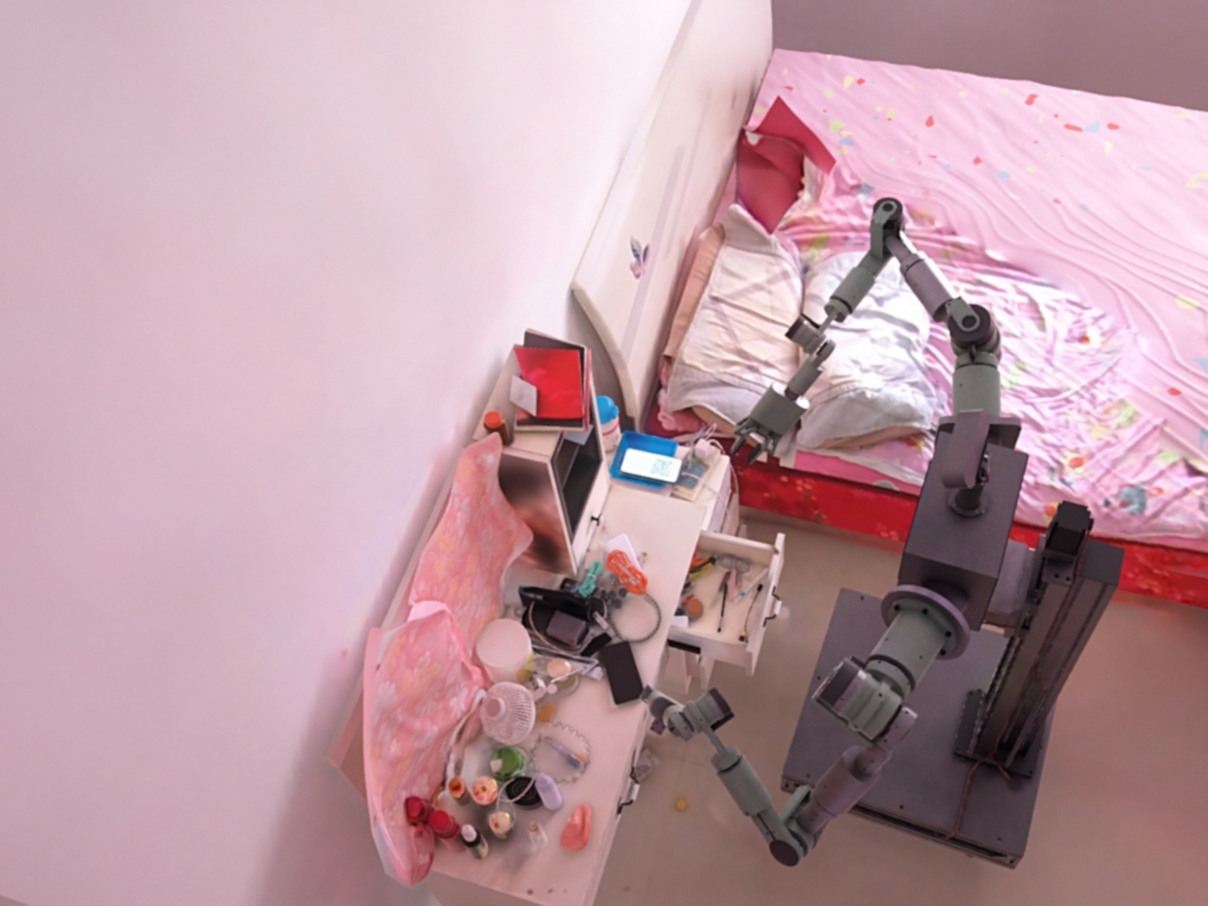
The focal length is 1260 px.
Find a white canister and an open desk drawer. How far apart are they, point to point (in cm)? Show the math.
White canister: pixel (502, 653), depth ≈ 273.4 cm
Open desk drawer: pixel (767, 555), depth ≈ 304.8 cm
Offset across the image ≈ 64.4 cm
Depth offset = 304.8 − 273.4 = 31.4 cm
Total distance = √(offset across the image² + depth offset²) = √(64.4² + 31.4²) = 71.6 cm
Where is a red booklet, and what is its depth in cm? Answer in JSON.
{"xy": [554, 395], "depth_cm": 259.3}
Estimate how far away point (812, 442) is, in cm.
337.7
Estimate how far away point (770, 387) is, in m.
2.813
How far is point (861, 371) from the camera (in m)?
3.407
